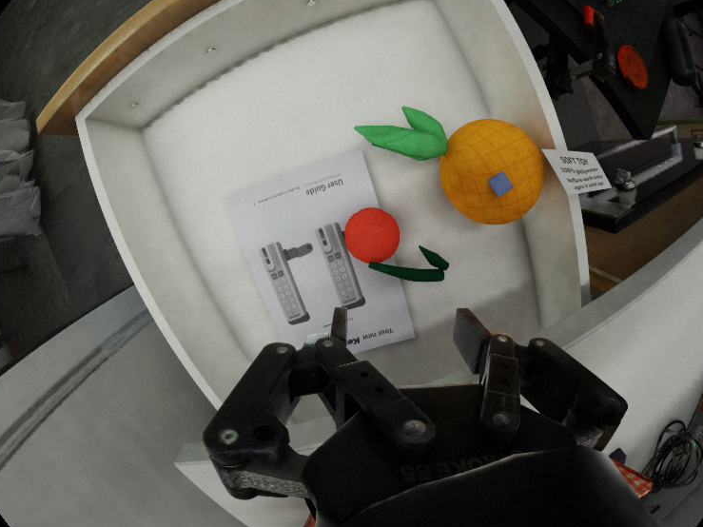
Question: The orange round lid at column 632, row 77 is how far from the camera?
[A] 461 mm
[B] 202 mm
[C] 134 mm
[D] 306 mm
Answer: B

Question: Is the red plush fruit at column 372, row 239 farther from the camera than the spot at column 320, row 257?
[A] No
[B] Yes
Answer: A

Question: I want to know how far the light grey panel at column 58, row 361 is from the camera.
[A] 72 mm
[B] 45 mm
[C] 114 mm
[D] 182 mm
Answer: D

Question: The spot at column 258, row 15 is it farther from camera than the spot at column 383, row 200?
[A] No
[B] Yes
Answer: A

Question: The spot at column 517, row 175: less than 90 mm from camera?
[A] Yes
[B] No
Answer: B

